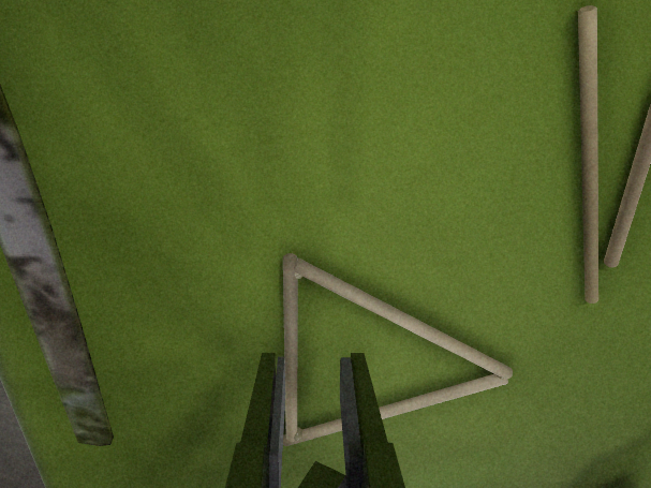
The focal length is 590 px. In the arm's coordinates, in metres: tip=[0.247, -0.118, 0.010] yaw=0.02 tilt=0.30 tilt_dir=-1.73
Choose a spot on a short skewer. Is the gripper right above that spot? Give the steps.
Short skewer: at (633, 190)
Going straight down, the gripper lands at: (317, 298)
Gap right in the picture ≈ 0.089 m
Gap up in the picture ≈ 0.050 m
Picture right, in the arm's axes = (cos(yaw), sin(yaw)) = (cos(0.02), sin(0.02)) = (1.000, 0.020)
Picture up, in the arm's axes = (-sin(yaw), cos(yaw)) = (-0.020, 1.000)
Move = gap right × picture right + gap up × picture up = 0.089 × (1.000, 0.020) + 0.050 × (-0.020, 1.000) = (0.088, 0.052) m
Goal = tip + move = (0.247, -0.118) + (0.088, 0.052) = (0.335, -0.066) m
Length of the move = √(0.088² + 0.052²) = 0.102 m
Lined up (within 0.02 m)? 0.102 ≥ 0.02, so no
